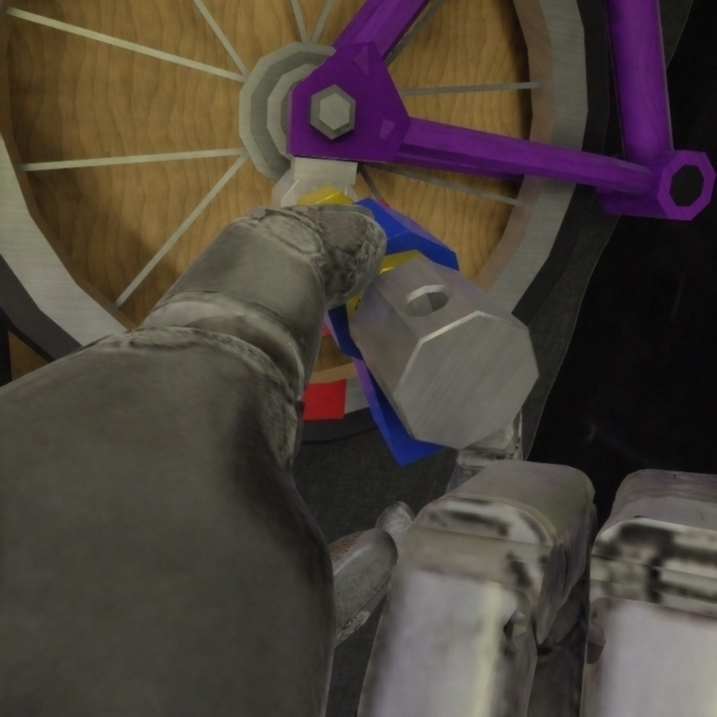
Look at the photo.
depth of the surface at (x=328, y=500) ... 0.350 m.
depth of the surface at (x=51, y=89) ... 0.250 m.
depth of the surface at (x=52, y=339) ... 0.234 m.
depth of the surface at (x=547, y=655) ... 0.083 m.
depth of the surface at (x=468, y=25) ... 0.290 m.
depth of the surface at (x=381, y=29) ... 0.207 m.
